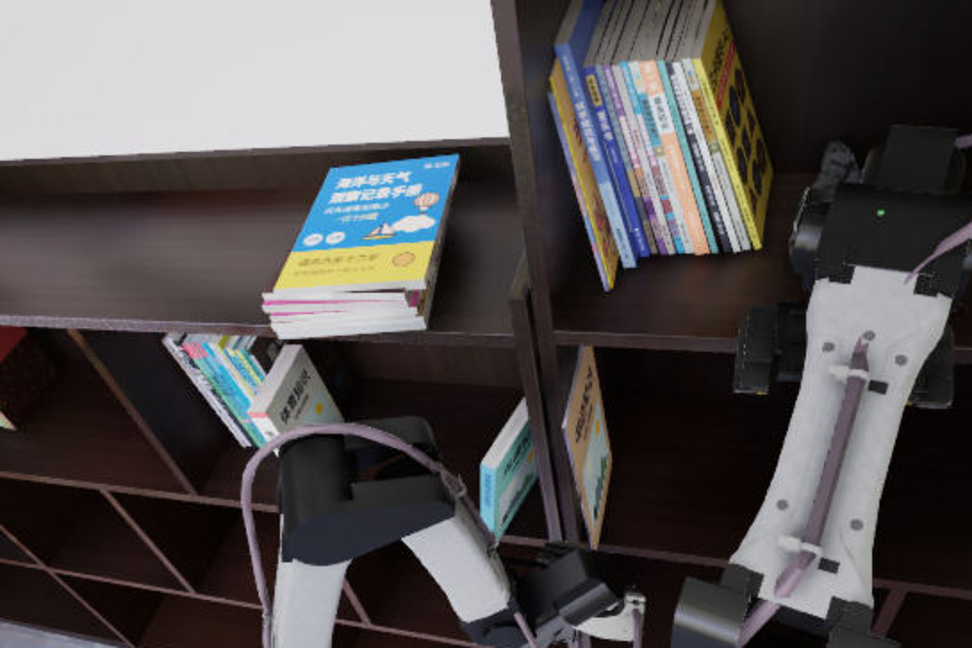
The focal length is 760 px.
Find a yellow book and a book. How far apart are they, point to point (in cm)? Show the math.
Yellow book: at (746, 170), depth ≈ 76.8 cm
Book: at (632, 15), depth ≈ 74.7 cm
Offset in the image plane ≈ 18.8 cm
Depth offset = 76.8 - 74.7 = 2.1 cm
Straight-line distance = √(offset in the image plane² + depth offset²) = √(18.8² + 2.1²) = 18.9 cm
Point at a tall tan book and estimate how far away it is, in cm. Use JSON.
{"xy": [598, 465], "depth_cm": 102.4}
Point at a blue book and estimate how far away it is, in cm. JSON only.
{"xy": [580, 34], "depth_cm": 69.1}
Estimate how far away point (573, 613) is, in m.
0.77
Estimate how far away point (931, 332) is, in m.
0.37
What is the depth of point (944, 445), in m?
1.03
